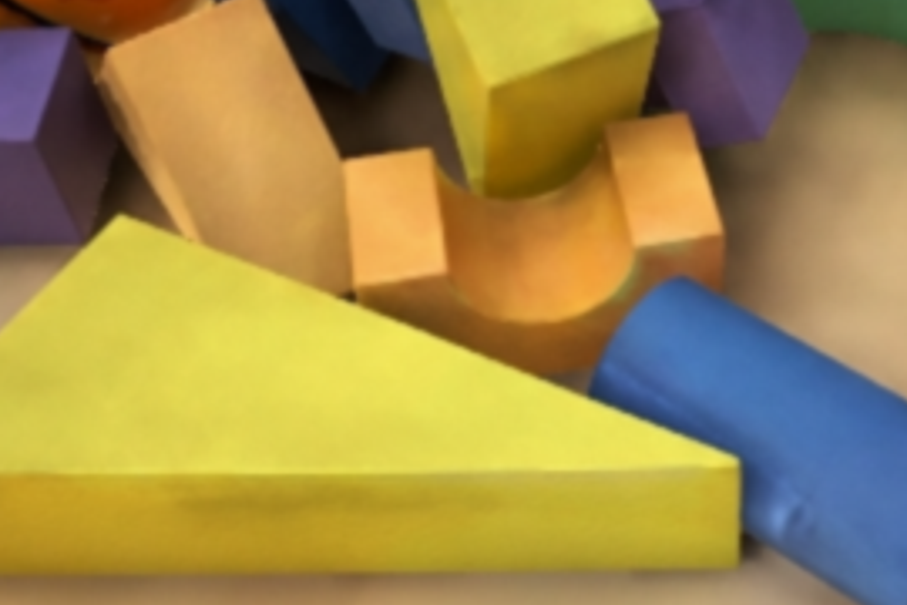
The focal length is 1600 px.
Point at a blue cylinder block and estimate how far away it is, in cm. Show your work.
Pixel: (817, 472)
Edges: (745, 531), (844, 366)
Size in pixels = √((844 - 745)² + (531 - 366)²) = 192 px
Real size ≈ 3.6 cm
Distance from the camera = focal length × real size / size in pixels = 1600 × 3.6 / 192 = 30.0 cm
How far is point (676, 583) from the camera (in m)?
0.315
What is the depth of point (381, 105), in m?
0.415
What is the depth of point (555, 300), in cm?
34.1
